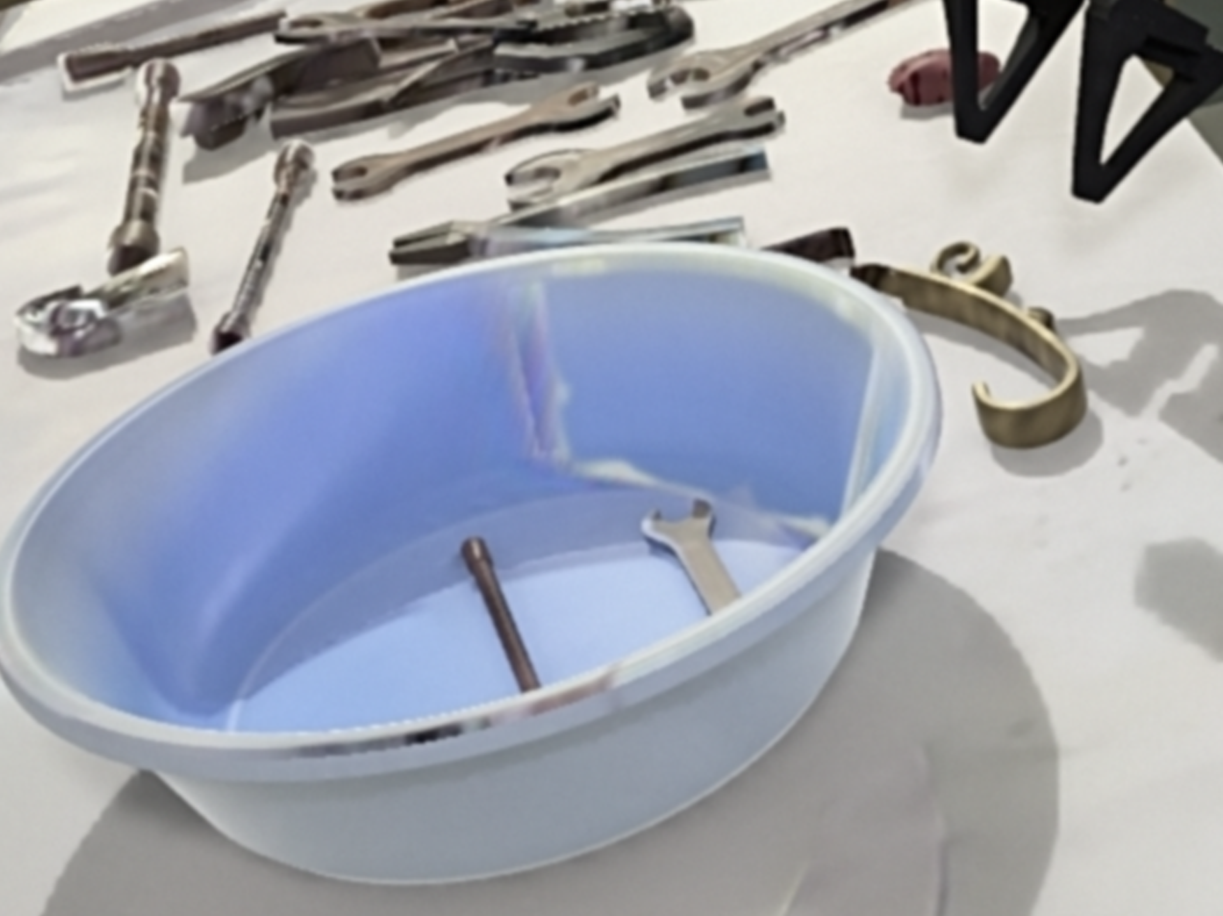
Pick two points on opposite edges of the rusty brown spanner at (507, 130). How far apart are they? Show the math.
True span ~ 14.4 cm
Edge pixels: (330, 190), (618, 94)
Span in the image = sqrt((618 - 330)**2 + (190 - 94)**2) = 304 px
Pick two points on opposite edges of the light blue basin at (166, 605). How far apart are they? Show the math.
True span ~ 29.3 cm
Edge pixels: (34, 719), (943, 416)
Span in the image = sqrt((943 - 34)**2 + (719 - 416)**2) = 958 px
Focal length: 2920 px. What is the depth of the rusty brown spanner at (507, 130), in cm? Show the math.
Depth = focal length * true span / span in the image = 2920 * 14.4 / 304 = 138.3 cm
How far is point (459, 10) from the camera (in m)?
1.51
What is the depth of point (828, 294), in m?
1.05
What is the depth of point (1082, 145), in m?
1.11
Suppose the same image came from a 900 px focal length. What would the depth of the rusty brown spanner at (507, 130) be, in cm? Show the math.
Depth = focal length * true span / span in the image = 900 * 14.4 / 304 = 42.6 cm
